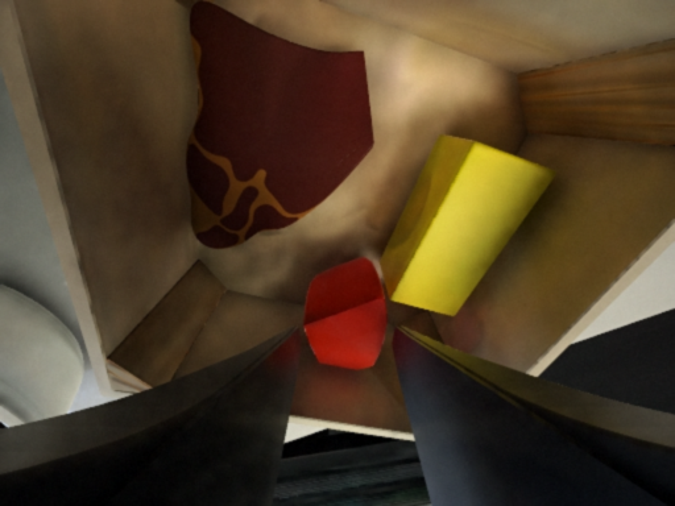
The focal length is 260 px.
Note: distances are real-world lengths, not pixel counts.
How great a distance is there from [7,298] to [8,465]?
0.598ft

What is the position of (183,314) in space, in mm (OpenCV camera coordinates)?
(-62, 25, 103)

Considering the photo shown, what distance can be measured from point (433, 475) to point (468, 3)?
0.368ft

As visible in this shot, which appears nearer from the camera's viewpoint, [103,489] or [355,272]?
[103,489]

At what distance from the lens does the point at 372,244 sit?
121 mm

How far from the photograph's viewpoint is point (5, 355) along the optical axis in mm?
113

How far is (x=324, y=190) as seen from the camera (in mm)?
98

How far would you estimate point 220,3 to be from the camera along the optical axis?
80 mm

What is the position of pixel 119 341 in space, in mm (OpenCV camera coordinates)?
(-67, 27, 79)

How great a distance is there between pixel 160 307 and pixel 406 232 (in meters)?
0.10

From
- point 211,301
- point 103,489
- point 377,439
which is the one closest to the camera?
point 103,489

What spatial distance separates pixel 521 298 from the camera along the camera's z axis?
0.09 meters

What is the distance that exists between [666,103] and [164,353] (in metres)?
0.15

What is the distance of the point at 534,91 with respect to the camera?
85mm

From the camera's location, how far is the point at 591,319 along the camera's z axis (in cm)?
6.7

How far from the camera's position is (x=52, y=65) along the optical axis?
0.04 metres

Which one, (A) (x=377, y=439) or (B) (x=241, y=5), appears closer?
(B) (x=241, y=5)
